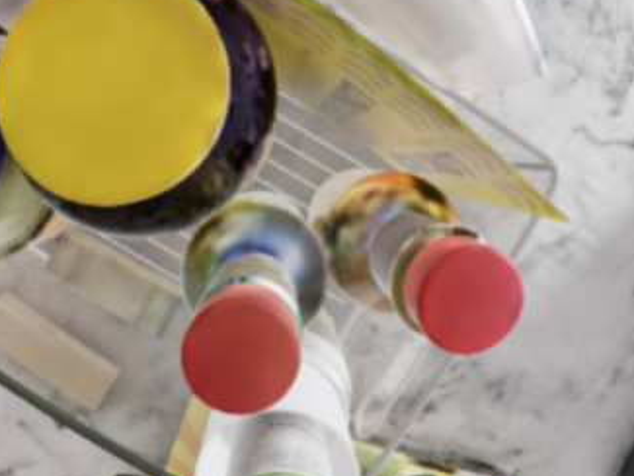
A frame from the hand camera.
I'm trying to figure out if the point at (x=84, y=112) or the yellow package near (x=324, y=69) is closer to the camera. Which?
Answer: point at (x=84, y=112)
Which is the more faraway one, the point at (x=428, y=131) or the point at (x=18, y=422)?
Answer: point at (x=18, y=422)
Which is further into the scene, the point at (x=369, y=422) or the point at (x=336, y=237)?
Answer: point at (x=369, y=422)
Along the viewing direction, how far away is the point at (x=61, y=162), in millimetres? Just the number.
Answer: 125
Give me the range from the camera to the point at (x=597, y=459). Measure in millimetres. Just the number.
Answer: 329
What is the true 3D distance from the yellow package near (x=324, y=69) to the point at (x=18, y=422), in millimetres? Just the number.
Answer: 264
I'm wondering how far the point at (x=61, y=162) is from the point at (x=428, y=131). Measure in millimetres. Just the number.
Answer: 95
